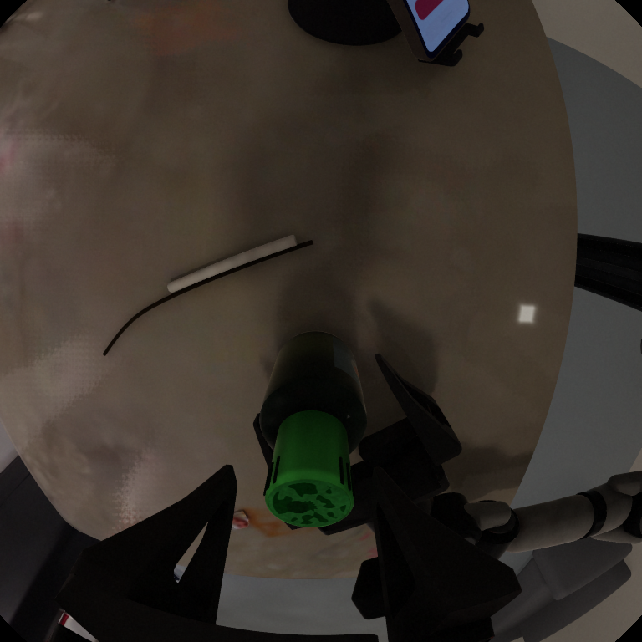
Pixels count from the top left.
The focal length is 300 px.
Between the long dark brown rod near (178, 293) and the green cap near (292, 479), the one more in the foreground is the green cap.
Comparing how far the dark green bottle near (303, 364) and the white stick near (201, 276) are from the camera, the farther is the white stick.
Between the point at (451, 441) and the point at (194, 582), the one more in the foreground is the point at (194, 582).
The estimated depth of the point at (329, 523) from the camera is 110 millimetres.
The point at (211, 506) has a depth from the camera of 85 millimetres.
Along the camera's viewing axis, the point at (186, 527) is 66 millimetres out.
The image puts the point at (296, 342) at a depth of 204 millimetres.
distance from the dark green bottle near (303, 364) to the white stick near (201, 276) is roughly 102 millimetres
